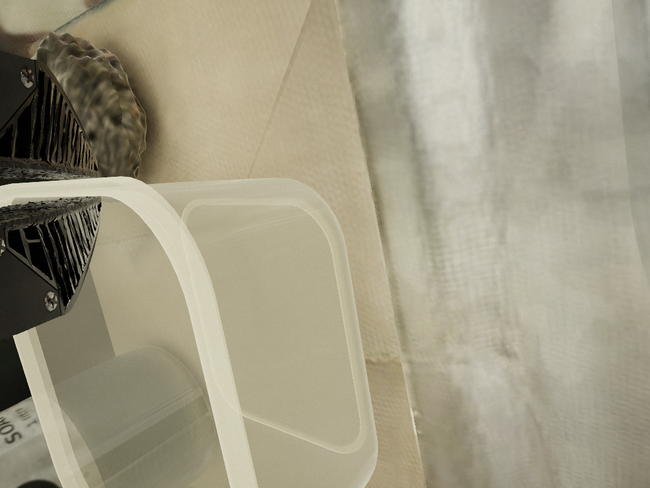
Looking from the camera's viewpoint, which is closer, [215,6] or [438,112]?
[438,112]

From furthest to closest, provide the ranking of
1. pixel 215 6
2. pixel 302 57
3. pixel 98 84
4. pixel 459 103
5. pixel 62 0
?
pixel 62 0 > pixel 98 84 > pixel 215 6 > pixel 302 57 > pixel 459 103

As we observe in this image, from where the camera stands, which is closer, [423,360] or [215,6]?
[423,360]

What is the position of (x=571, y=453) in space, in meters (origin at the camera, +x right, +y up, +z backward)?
(0.070, -0.060, -0.168)

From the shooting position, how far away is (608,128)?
13.6 cm

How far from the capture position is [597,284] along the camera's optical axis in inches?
5.85

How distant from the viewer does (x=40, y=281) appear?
0.139 m

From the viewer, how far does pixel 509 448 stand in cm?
17.7

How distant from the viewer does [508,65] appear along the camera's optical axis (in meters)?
0.148

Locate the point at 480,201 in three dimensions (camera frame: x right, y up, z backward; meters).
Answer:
(0.043, 0.012, -0.161)

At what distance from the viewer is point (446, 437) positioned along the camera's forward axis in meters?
0.182

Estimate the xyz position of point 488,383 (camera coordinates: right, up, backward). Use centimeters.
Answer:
(4.8, -4.1, -17.3)

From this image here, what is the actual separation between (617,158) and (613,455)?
8.1cm

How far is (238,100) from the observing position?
0.230 metres

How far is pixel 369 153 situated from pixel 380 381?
9.5cm

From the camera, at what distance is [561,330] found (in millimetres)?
159

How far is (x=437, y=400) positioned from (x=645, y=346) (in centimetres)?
6.1

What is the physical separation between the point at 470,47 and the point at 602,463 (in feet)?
0.389

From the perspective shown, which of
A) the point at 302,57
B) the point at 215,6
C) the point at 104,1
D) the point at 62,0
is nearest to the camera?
the point at 302,57

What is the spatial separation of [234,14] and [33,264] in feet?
0.404

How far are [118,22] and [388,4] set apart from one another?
16.6cm

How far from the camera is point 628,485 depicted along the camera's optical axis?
15.9 cm

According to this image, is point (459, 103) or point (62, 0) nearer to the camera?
point (459, 103)
